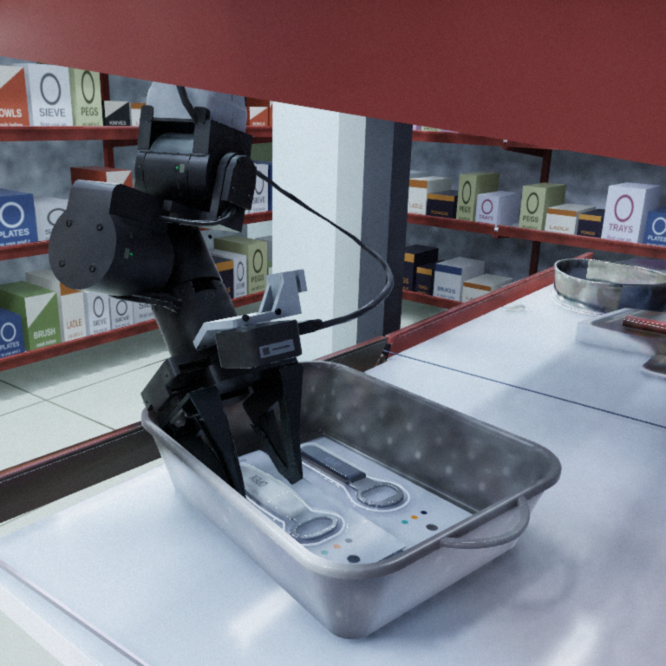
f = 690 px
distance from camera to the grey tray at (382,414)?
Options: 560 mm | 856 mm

560 mm

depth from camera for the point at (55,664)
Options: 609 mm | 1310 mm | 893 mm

1310 mm

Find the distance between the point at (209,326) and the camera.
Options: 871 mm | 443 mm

443 mm

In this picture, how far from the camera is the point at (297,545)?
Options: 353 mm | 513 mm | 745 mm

353 mm

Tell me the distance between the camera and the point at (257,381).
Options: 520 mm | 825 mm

520 mm

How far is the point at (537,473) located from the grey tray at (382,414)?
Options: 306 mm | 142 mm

142 mm

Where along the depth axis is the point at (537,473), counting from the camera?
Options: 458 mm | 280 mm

458 mm

